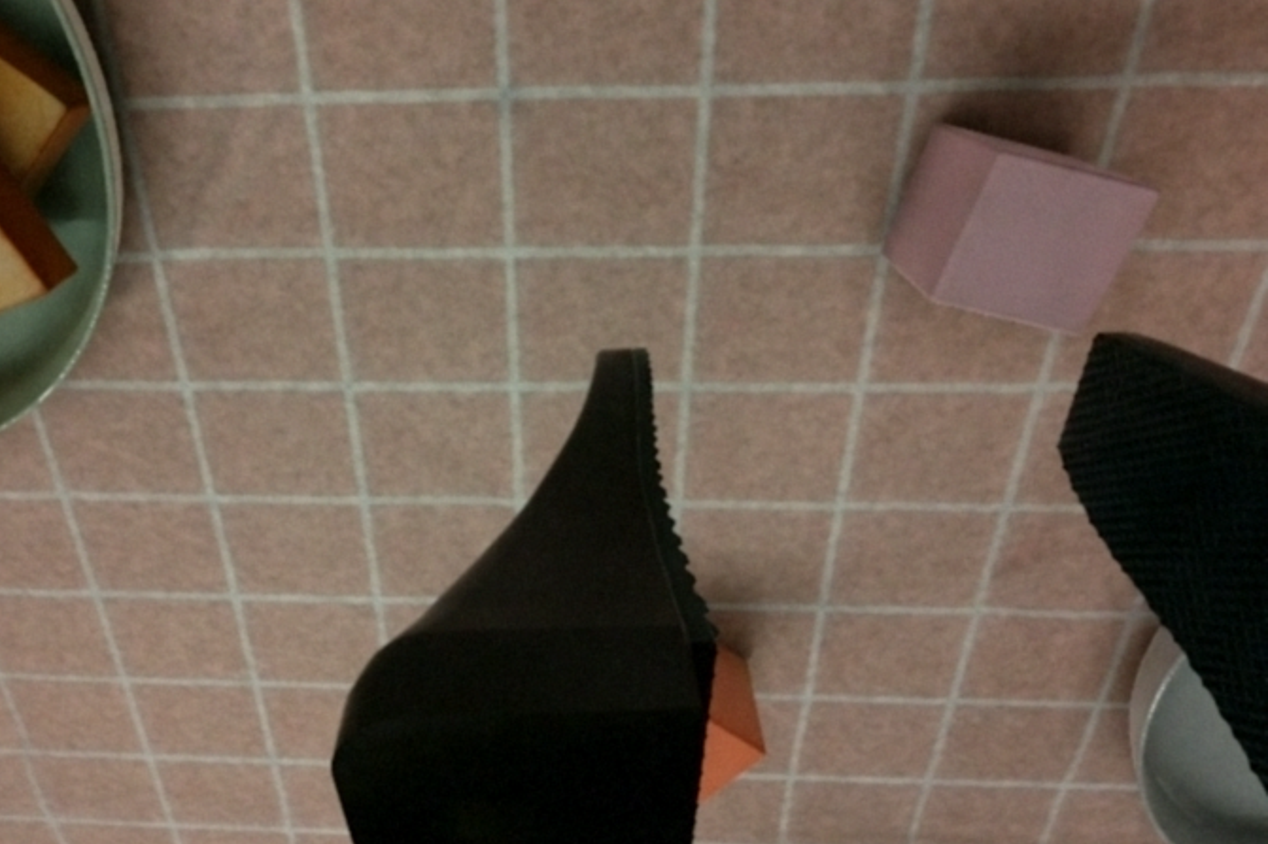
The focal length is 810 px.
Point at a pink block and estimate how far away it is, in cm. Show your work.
Pixel: (1032, 259)
Edge pixels: (988, 314), (1046, 151)
Span in the image = √((1046 − 988)² + (314 − 151)²) = 173 px
True span ≈ 3.6 cm
Distance = focal length × true span ÷ span in the image = 810 × 3.6 ÷ 173 = 16.9 cm
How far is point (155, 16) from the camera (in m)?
0.187
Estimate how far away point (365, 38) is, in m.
0.187
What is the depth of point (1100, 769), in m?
0.276
